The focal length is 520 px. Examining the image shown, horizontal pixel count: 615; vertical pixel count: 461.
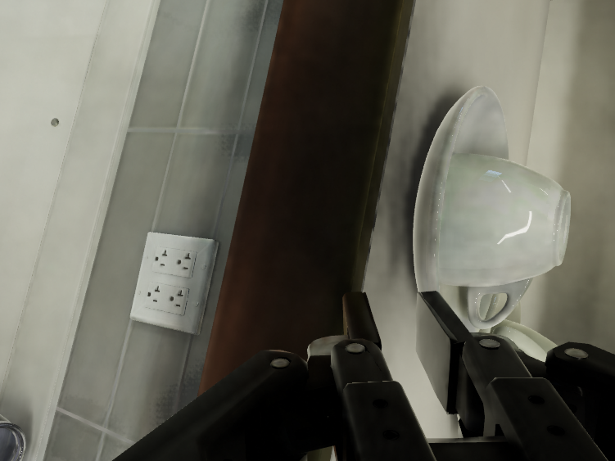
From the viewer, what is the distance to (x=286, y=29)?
0.226m

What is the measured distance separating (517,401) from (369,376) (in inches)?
1.19

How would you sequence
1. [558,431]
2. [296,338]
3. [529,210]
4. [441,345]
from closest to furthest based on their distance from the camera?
[558,431] → [441,345] → [296,338] → [529,210]

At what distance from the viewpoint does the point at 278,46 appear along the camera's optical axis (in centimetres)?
22.6

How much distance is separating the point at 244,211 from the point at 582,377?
138 mm

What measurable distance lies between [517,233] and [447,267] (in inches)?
1.27

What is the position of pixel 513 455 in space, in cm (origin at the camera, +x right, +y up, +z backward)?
(3.7, -4.0, -9.3)

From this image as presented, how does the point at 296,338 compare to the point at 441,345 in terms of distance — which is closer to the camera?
the point at 441,345

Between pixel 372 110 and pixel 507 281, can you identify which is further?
pixel 507 281

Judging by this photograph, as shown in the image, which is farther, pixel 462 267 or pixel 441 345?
pixel 462 267

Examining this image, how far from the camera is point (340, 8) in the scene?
0.214 meters

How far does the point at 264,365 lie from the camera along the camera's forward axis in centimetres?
11.9

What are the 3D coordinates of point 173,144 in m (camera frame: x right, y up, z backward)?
(-0.184, 0.117, -0.716)

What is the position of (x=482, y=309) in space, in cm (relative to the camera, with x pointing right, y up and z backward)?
(9.1, -4.1, -27.3)

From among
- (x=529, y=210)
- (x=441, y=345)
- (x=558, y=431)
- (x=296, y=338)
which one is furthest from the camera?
(x=529, y=210)

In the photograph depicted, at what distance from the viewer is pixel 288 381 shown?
115 millimetres

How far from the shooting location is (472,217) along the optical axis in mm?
217

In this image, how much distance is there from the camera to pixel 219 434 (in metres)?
0.097

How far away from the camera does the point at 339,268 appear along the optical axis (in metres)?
0.188

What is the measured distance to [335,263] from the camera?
7.45 inches

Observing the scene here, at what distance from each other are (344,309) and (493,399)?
66 mm

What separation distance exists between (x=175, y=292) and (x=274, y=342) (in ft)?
1.567

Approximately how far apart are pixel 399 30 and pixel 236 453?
6.30 inches
